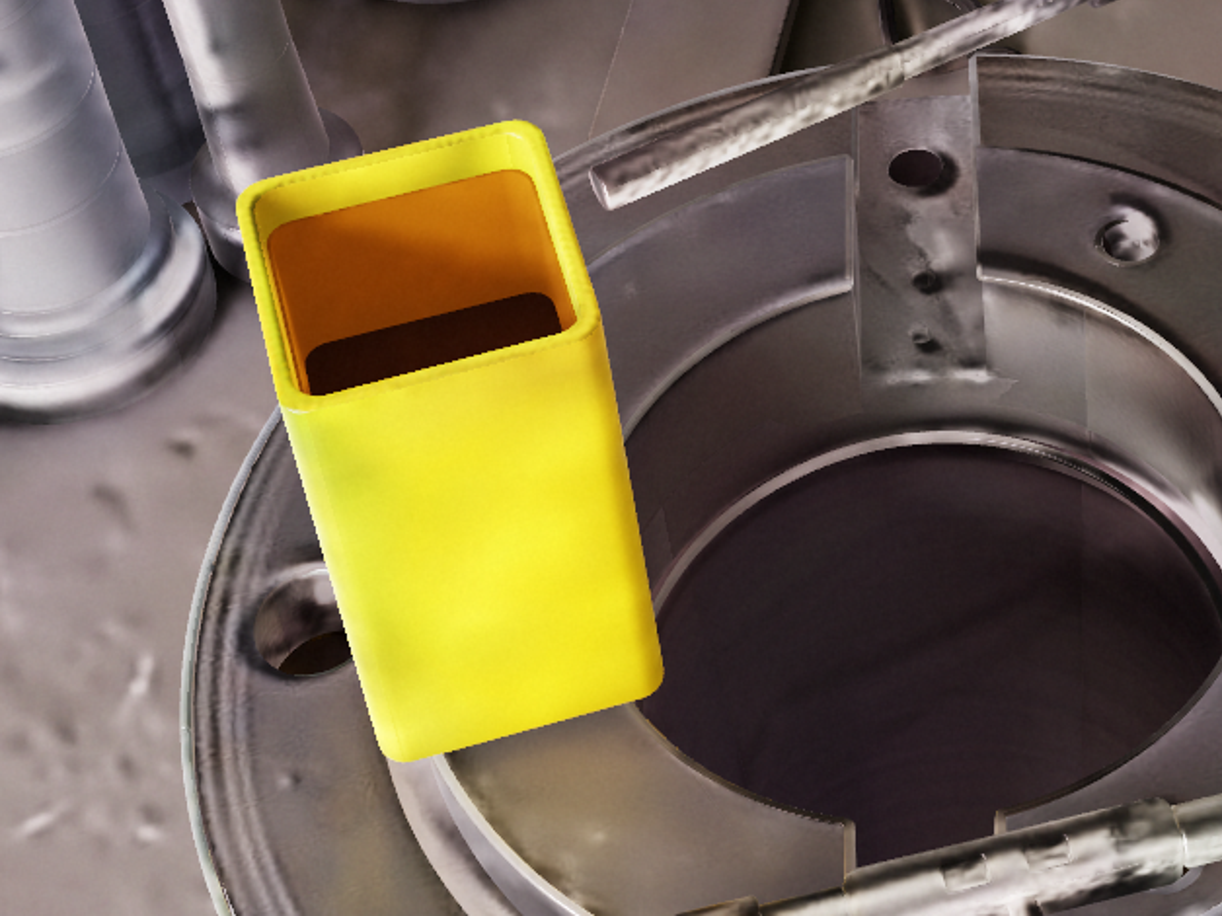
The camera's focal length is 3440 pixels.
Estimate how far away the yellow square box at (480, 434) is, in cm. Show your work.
Physical size ≈ 5.0 cm
Edges: (302, 479), (615, 401)
Apparent size = √((615 − 302)² + (479 − 401)²) = 323 px
Depth = focal length × physical size ÷ apparent size = 3440 × 5.0 ÷ 323 = 53.3 cm
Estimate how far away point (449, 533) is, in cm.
55.7
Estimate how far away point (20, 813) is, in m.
1.749
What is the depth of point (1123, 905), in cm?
57.5
